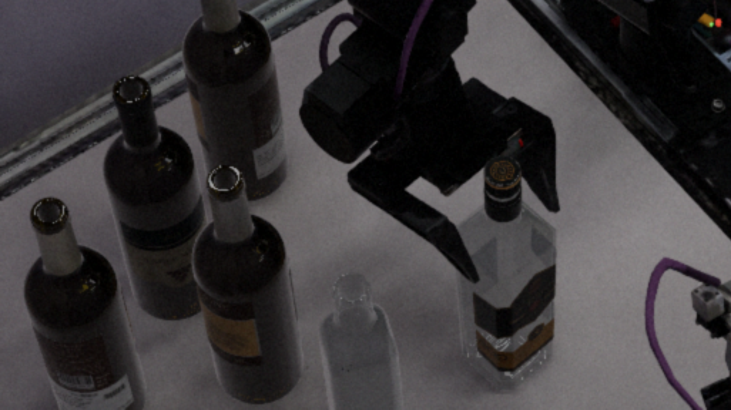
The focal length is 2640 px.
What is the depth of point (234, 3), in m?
2.120
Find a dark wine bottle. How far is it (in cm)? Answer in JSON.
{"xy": [250, 111], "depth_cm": 219.6}
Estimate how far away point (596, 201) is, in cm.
230.1
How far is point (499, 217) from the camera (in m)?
2.014
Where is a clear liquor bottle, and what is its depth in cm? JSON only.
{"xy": [523, 265], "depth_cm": 204.4}
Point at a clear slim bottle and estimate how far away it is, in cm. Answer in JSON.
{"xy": [345, 362], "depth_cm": 199.8}
